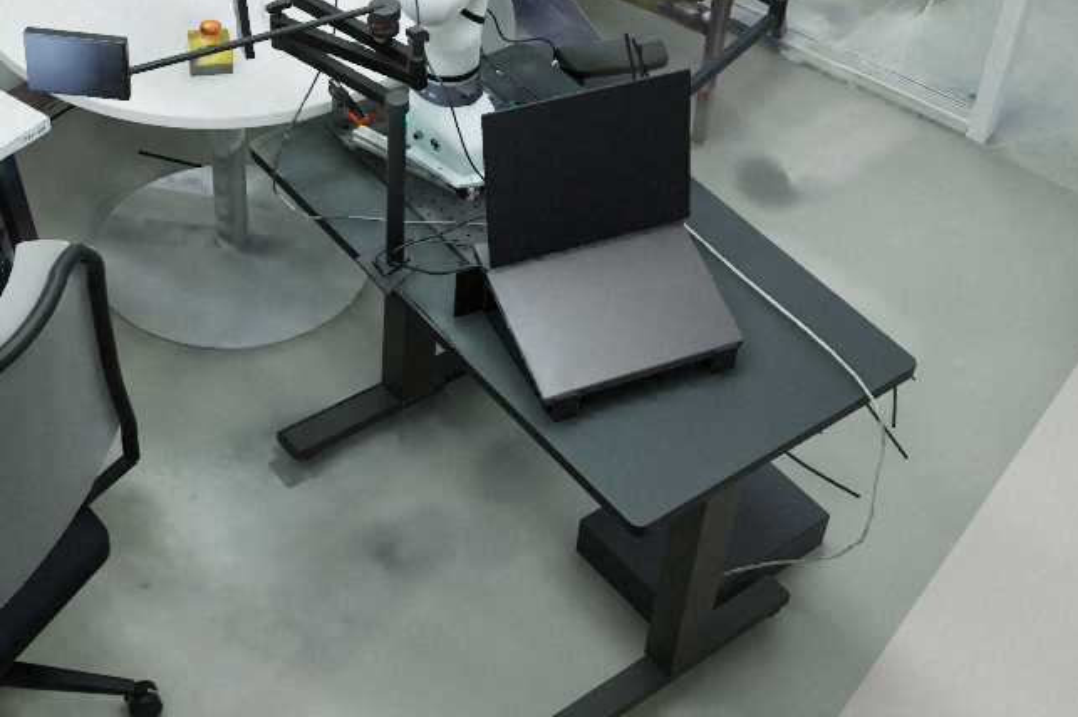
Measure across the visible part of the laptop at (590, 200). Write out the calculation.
Real span ≈ 44.0 cm
Edges: (567, 93), (630, 380)
Apparent span = √((630 - 567)² + (380 - 93)²) = 294 px
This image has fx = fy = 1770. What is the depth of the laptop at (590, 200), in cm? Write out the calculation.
Distance = focal length · real span / apparent span = 1770 · 44.0 / 294 = 264.9 cm
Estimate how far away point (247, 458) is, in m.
3.518
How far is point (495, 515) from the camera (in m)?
3.487
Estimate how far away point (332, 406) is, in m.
3.554
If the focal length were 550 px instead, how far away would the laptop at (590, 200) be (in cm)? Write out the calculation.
Distance = focal length · real span / apparent span = 550 · 44.0 / 294 = 82.3 cm
